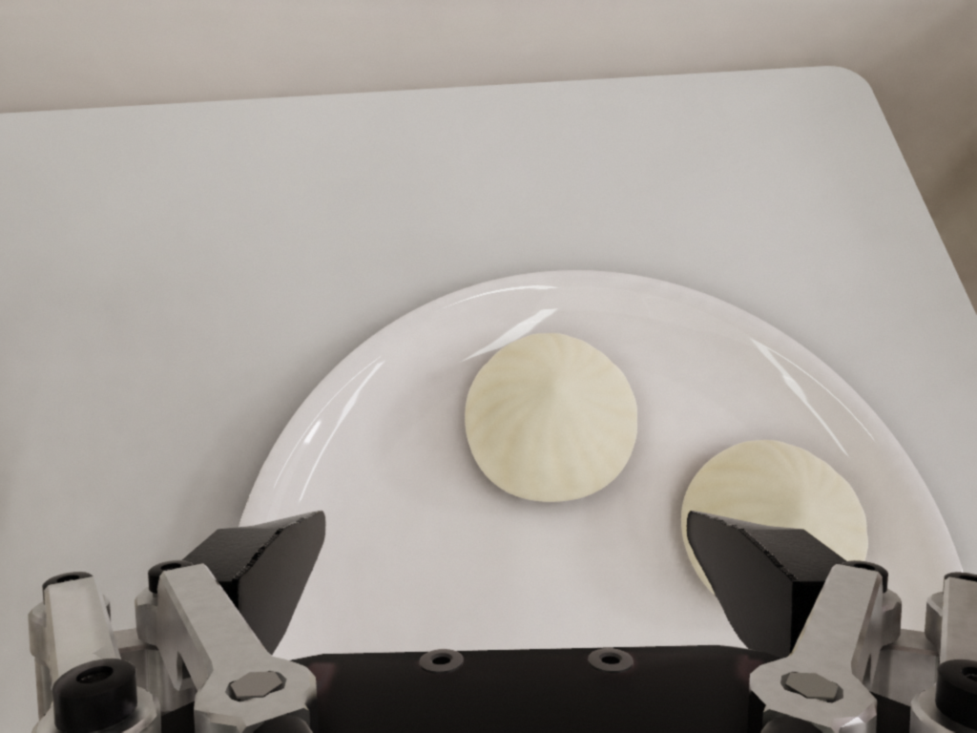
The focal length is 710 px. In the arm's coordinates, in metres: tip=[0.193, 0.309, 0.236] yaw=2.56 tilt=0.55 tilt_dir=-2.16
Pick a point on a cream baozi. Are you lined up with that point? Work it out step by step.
Cream baozi: pixel (543, 416)
Going straight down, the gripper lands at: (496, 601)
Offset right in the picture ≈ 0.020 m
Offset up in the picture ≈ 0.070 m
Picture right, in the arm's axes = (cos(yaw), sin(yaw)) = (cos(2.56), sin(2.56)) = (-0.836, 0.549)
Picture up, in the arm's axes = (-sin(yaw), cos(yaw)) = (-0.549, -0.836)
Move = offset right × picture right + offset up × picture up = 0.020 × (-0.836, 0.549) + 0.070 × (-0.549, -0.836) = (-0.055, -0.048) m
Target = tip + move = (0.193, 0.309) + (-0.055, -0.048) = (0.138, 0.261) m
Distance to move = √((-0.055)² + (-0.048)²) = 0.073 m
Lined up (within 0.02 m)? 0.073 ≥ 0.02, so no
